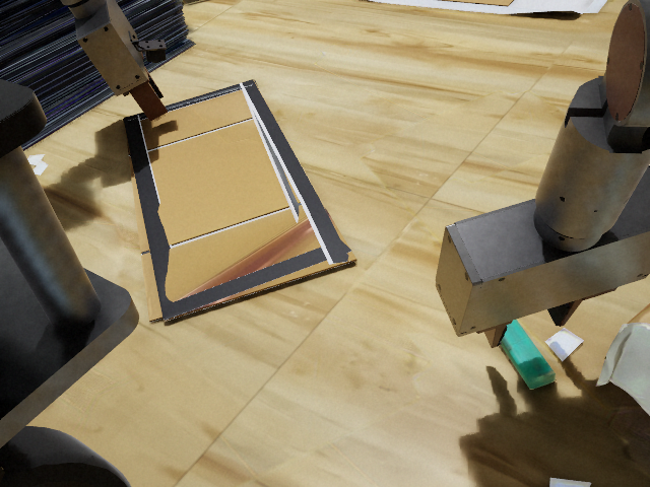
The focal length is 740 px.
Let me know the depth of the brown cardboard panels seen at (148, 284). I need it in millimetres. Number only. 756
Where along the depth axis is the tan rectangular panel seen at (214, 153), counting from the camera, in millimetres? Number only. 926
In this picture, how far from the camera is the surface at (602, 202), in millimetres? Number only. 391
At what distance from the camera does the surface at (461, 242) appear, in millimetres? Number only. 451
Who is nearer to the camera, the surface at (27, 330) or the surface at (244, 266)? surface at (27, 330)
Check if the surface at (10, 427) is closer to camera than the surface at (173, 31). True or false? true
Range to the surface at (151, 149), in millimetres? Number only. 965
